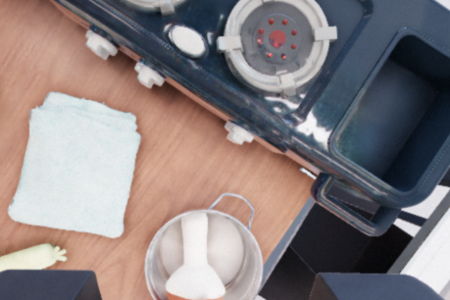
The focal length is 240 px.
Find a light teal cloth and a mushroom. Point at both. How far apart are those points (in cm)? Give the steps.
Light teal cloth: pixel (64, 129), depth ≈ 21.9 cm
Mushroom: pixel (196, 283), depth ≈ 19.2 cm
Gap in the image plane ≈ 17.1 cm
Depth gap = 21.9 - 19.2 = 2.7 cm
Total distance = sqrt(gap in the image plane^2 + depth gap^2) = sqrt(17.1^2 + 2.7^2) = 17.3 cm
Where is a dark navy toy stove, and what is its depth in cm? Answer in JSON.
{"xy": [309, 25], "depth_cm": 18.6}
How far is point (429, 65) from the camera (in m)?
0.20
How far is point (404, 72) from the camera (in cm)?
21.9
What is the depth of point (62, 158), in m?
0.22
